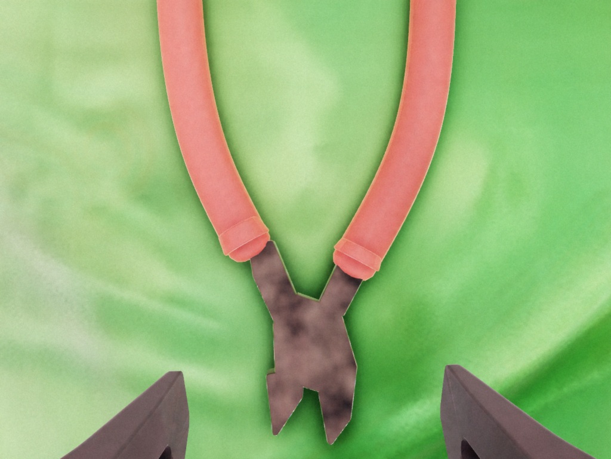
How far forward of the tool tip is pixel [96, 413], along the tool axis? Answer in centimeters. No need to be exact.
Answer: 6 cm.
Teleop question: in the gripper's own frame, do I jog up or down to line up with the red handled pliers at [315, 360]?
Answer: Down.
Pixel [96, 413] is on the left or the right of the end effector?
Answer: Left.
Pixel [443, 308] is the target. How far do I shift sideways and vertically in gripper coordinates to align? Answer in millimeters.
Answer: Right: 49 mm / down: 30 mm.
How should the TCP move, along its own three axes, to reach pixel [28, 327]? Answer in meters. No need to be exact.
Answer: Left: 0.10 m / down: 0.04 m / forward: 0.07 m.
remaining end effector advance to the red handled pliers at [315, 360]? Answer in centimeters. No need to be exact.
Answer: 6 cm.
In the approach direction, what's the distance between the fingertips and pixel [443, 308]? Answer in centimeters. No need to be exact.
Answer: 7 cm.
